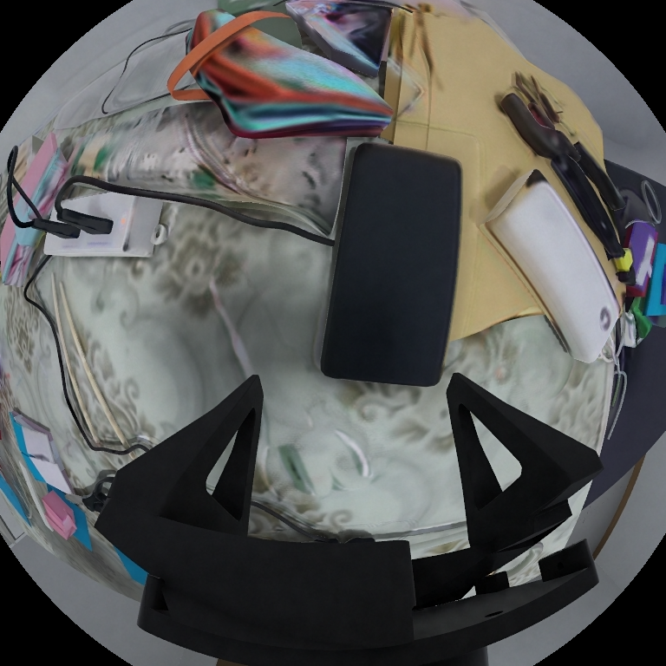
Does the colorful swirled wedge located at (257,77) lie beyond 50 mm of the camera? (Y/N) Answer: Y.
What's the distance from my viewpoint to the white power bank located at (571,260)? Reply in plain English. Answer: 136 mm, roughly.
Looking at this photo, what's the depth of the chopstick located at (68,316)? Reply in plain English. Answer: It's 173 mm away.
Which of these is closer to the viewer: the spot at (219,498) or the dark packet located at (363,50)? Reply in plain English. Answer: The closer one is the spot at (219,498).
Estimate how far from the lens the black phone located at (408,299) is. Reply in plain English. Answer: It's roughly 164 mm from the lens.
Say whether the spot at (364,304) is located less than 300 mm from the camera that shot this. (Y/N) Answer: Y.
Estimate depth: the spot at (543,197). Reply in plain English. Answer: The camera is 131 mm from the spot at (543,197).
